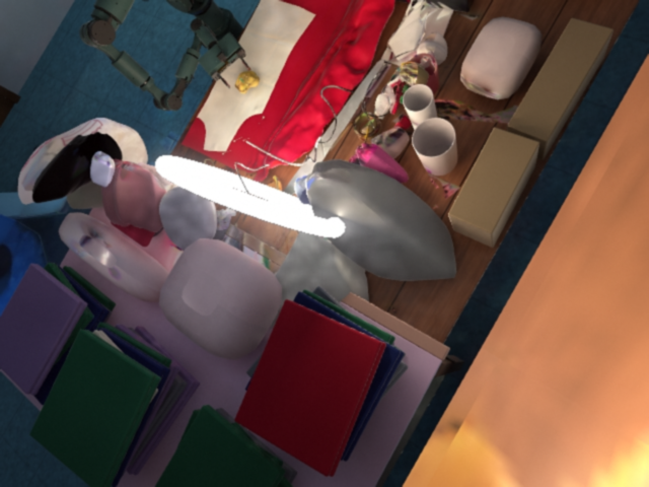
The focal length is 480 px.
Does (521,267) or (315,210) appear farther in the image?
(521,267)

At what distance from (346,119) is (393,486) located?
1551 mm

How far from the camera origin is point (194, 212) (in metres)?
1.383

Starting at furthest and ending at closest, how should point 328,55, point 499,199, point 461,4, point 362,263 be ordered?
point 328,55 > point 461,4 > point 362,263 > point 499,199

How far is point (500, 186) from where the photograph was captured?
1.193m

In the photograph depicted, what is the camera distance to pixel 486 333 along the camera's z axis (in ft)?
6.748

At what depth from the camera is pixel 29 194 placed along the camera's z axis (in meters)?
1.557

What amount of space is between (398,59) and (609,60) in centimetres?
121.6

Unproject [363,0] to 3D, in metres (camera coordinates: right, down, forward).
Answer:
(0.131, -0.816, 1.599)

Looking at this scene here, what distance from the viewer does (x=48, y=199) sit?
143.2 cm

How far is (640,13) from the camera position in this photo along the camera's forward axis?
84.08 inches

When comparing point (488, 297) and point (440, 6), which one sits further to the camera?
point (488, 297)

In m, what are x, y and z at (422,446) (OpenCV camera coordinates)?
(0.420, 0.873, 2.042)

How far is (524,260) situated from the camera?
6.791 feet

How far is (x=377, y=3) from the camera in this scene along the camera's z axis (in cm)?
156.8

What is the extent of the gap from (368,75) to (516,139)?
0.561 meters

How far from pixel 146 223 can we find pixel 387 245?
2.373 ft
